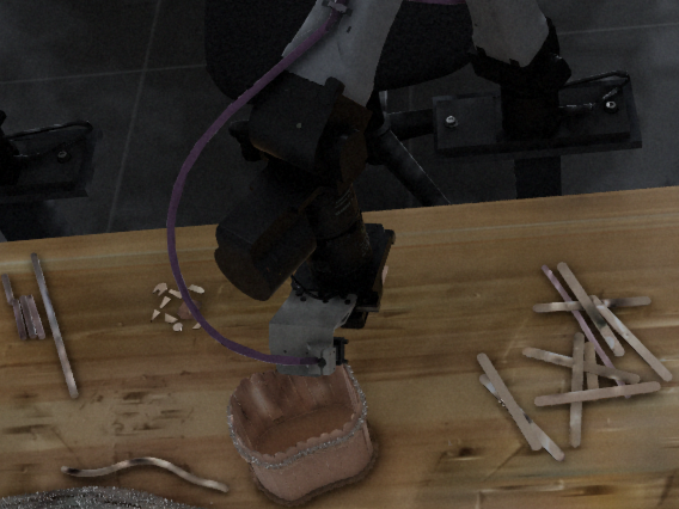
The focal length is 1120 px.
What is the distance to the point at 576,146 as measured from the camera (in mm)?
1188

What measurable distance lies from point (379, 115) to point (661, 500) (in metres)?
1.21

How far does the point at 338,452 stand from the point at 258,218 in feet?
0.75

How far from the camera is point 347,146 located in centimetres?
83.4

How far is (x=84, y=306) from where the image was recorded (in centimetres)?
117.6

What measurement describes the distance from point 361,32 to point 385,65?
2.863ft

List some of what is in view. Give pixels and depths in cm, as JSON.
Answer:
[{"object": "basket", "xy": [305, 468], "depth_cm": 96.1}, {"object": "silver glitter tinsel strands", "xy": [30, 508], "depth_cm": 103.2}]

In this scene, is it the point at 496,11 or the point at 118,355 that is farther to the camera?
the point at 118,355

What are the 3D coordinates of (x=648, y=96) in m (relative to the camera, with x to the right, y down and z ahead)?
(0.626, -0.321, 2.213)

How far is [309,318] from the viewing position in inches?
36.51

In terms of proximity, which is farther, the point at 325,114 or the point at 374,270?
the point at 374,270

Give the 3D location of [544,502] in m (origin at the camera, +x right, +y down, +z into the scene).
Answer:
(0.176, 0.213, 0.957)

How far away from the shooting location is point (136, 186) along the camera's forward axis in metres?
2.30

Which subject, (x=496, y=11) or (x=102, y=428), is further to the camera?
(x=102, y=428)

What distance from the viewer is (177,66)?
2506mm

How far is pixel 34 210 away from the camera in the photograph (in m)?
1.35

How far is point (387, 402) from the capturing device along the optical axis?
1.04 meters

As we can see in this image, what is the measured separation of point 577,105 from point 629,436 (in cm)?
38.6
